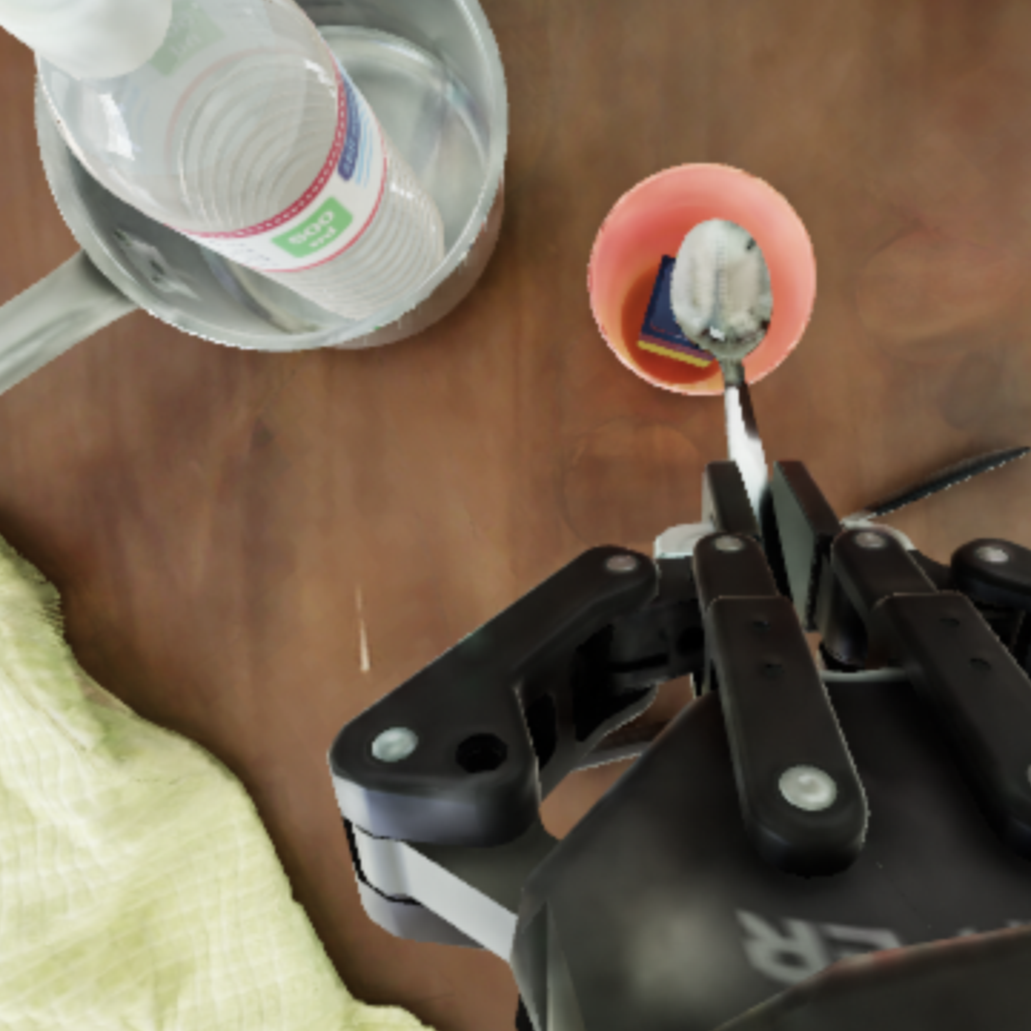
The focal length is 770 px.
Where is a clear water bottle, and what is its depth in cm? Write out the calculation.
Pixel: (287, 144)
Opposite edges: (160, 223), (332, 51)
Span in the image = sqrt((332 - 160)^2 + (223 - 51)^2) = 243 px
Real span ≈ 6.0 cm
Distance = focal length * real span / span in the image = 770 * 6.0 / 243 = 19.0 cm
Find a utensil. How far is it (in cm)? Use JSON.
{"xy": [711, 305], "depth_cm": 22.2}
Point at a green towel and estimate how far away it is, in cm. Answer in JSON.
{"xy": [50, 843], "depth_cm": 31.8}
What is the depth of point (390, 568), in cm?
34.7
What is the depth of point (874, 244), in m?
0.342
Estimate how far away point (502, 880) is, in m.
0.081
